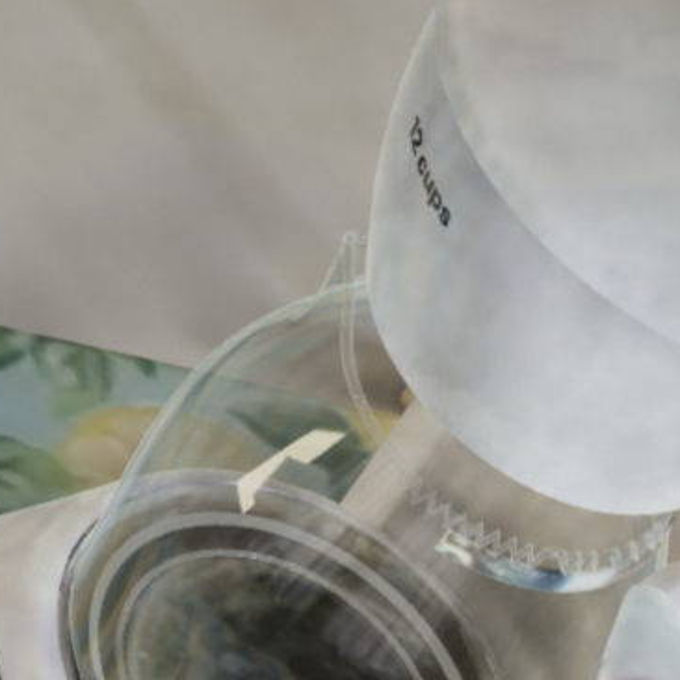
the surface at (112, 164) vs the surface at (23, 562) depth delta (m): 1.37
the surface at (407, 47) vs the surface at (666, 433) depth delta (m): 1.71
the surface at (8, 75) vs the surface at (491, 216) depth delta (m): 1.57
